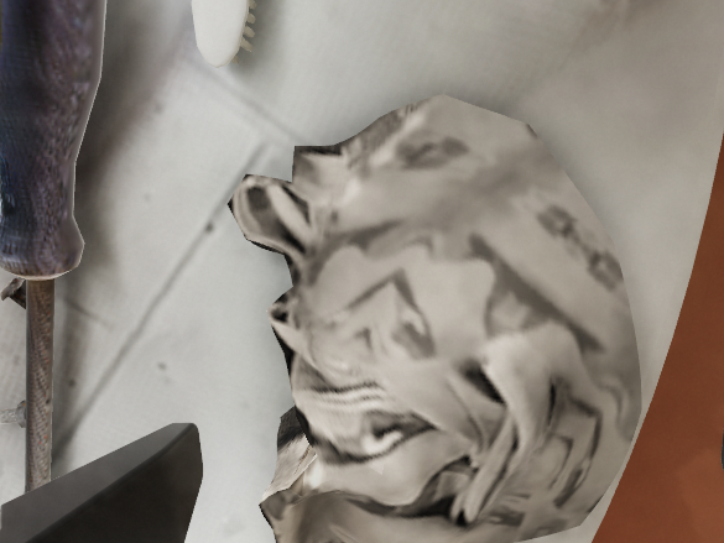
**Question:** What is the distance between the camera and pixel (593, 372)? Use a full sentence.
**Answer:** The camera's distance to pixel (593, 372) comes out to 12.4 cm.

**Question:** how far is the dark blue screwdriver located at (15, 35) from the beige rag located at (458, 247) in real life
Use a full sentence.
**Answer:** From the beige rag located at (458, 247) to the dark blue screwdriver located at (15, 35) it is 9.5 cm.

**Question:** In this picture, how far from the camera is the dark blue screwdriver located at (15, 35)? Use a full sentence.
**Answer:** The camera is separated from the dark blue screwdriver located at (15, 35) by 12.3 cm.

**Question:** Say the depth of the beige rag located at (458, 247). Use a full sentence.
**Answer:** In camera coordinates, the beige rag located at (458, 247) has a depth of 12.8 cm.

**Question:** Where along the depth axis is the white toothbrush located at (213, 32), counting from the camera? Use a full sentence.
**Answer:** The white toothbrush located at (213, 32) is at a depth of 13.3 cm.

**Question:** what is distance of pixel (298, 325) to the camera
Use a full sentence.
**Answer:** Measured from the camera, pixel (298, 325) is 14.8 cm away.

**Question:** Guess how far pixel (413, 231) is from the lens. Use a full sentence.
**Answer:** Measured from the camera, pixel (413, 231) is 13.3 cm away.

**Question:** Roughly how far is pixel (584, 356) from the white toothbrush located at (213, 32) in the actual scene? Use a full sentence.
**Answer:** A straight line from pixel (584, 356) to the white toothbrush located at (213, 32) would be 10.0 cm long.

